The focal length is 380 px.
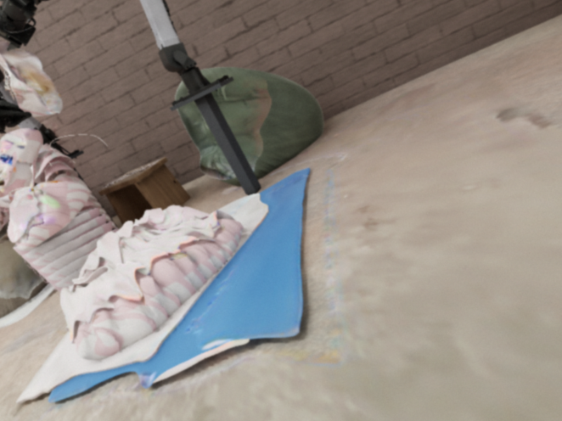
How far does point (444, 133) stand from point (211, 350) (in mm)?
808

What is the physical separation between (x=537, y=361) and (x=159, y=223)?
0.866 meters

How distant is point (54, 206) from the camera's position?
1.096 m

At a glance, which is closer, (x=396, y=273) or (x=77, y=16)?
(x=396, y=273)

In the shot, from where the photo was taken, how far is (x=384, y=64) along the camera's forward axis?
5.468 feet

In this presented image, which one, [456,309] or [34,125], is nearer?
[456,309]

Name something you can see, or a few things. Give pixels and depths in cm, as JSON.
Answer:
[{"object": "white sheet", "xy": [65, 360], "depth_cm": 85.9}, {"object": "blue mat", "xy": [253, 300], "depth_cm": 71.6}]

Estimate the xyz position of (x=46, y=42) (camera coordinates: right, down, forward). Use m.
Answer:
(-1.045, -0.748, 1.718)

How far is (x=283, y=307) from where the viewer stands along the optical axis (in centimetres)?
66.3

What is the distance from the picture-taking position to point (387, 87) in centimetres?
170.5

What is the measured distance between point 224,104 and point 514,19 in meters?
1.275

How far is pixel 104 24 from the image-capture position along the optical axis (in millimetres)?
1673

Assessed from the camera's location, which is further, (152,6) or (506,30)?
(506,30)

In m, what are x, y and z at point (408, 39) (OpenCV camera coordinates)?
(0.553, -0.740, 1.622)

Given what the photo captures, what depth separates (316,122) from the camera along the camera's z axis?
1507 mm

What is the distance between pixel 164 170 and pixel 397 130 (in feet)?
3.073

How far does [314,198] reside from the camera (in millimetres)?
1034

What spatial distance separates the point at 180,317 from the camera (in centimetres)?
79.3
